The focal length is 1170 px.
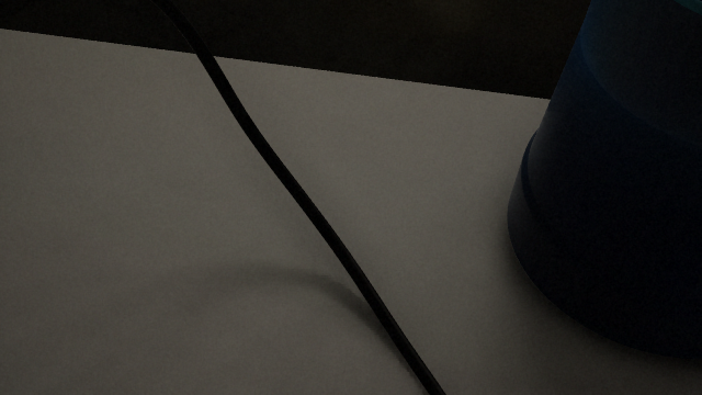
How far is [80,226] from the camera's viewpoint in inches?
10.72

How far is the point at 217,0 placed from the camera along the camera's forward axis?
1.40 meters

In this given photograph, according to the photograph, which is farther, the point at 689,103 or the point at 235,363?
the point at 235,363

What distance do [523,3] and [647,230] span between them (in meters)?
1.24

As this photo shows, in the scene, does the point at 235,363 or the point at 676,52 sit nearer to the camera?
the point at 676,52

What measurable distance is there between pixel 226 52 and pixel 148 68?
3.355 ft

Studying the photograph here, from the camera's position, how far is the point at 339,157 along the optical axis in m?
0.30

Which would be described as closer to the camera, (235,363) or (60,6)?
(235,363)

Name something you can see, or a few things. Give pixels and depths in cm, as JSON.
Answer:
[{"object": "black usb cable", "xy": [354, 270], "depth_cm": 26.2}]

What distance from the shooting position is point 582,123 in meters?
0.24

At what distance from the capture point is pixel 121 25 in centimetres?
134.8

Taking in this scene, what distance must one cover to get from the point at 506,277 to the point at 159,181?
8.7 centimetres

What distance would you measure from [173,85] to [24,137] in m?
0.04

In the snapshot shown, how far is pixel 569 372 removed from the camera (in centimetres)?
25.3

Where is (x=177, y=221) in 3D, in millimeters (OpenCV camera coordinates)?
(-41, 6, 276)

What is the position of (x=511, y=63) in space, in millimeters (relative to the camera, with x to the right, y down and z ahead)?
(186, -156, 1355)

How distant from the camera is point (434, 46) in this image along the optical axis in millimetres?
1366

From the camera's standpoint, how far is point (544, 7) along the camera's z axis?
1.44 meters
